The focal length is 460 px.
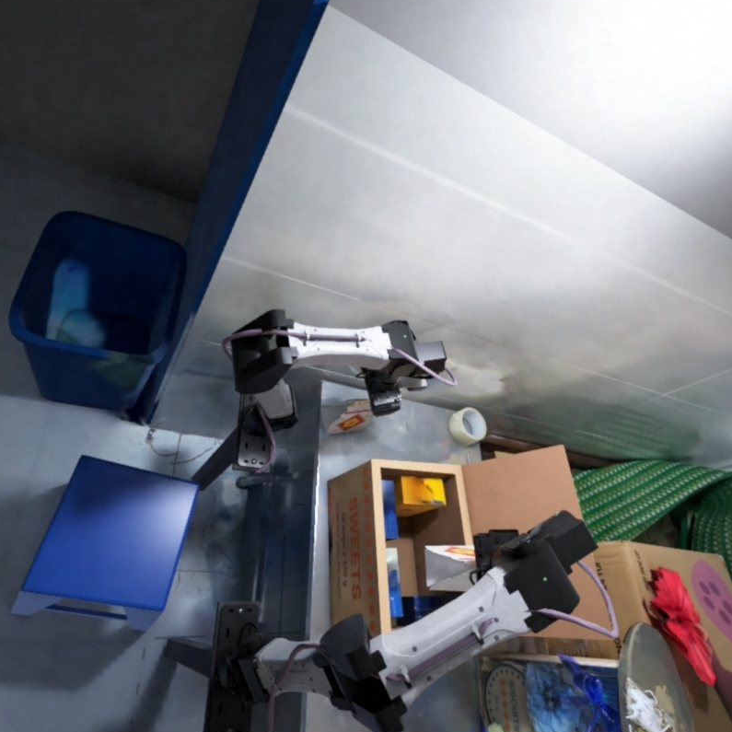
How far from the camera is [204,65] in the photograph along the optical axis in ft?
4.878

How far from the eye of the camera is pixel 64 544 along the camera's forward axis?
3.047 ft

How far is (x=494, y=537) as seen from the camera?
28.91 inches

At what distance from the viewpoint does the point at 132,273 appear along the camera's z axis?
57.01 inches

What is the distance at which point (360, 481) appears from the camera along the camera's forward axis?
38.08 inches

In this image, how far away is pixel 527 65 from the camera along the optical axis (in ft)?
1.688

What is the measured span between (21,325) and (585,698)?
1.387 m

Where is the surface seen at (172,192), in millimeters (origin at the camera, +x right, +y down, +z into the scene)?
(-858, -768, 1965)

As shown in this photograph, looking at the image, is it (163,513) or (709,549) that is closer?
(163,513)

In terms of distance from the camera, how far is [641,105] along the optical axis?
562 mm

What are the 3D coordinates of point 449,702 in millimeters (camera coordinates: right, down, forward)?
(175, 712, 1032)

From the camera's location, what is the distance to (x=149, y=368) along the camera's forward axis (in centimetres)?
126.0

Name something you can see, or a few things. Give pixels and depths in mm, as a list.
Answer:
- yellow carton [424,496]: 1009 mm
- blue plastic container [109,323]: 1610 mm
- blue stool [125,510]: 1006 mm
- white scalloped box [360,411]: 1101 mm
- white tape roll [458,427]: 1321 mm

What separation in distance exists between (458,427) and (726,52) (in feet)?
3.197

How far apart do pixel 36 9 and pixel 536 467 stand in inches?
74.70

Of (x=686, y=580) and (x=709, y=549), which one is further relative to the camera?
(x=709, y=549)

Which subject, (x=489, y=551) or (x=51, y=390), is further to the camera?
(x=51, y=390)

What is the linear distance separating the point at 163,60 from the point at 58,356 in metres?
1.056
